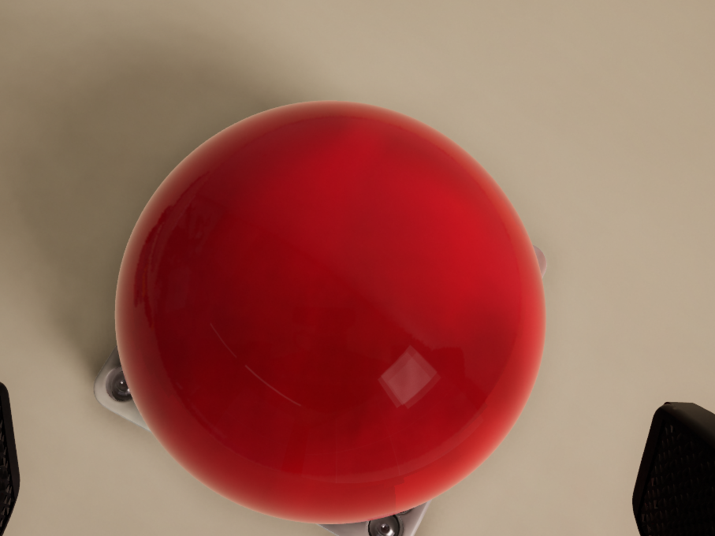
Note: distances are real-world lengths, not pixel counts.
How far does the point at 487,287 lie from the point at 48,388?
0.12 m

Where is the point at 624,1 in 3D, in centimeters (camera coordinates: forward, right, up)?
(24.6, 8.2, 8.2)

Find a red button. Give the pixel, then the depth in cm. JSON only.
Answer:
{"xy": [310, 379], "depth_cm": 13.6}

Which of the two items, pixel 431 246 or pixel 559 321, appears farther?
pixel 559 321

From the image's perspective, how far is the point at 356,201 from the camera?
0.14m

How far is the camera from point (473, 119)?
0.762 ft

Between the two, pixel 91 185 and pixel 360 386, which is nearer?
pixel 360 386

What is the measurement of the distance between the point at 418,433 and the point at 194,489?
0.272ft

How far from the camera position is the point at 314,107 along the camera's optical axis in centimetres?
16.1

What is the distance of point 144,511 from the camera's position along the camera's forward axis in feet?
0.65

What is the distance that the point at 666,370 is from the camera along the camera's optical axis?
217mm

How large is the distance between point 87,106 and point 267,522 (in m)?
0.13

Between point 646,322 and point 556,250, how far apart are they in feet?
0.10

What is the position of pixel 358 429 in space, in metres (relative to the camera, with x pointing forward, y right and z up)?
(0.139, 0.000, -0.028)

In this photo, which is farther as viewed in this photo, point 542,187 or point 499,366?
point 542,187

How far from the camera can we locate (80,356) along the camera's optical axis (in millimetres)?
207

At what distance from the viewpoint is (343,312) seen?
13.6 centimetres

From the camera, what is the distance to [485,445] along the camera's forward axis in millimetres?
154
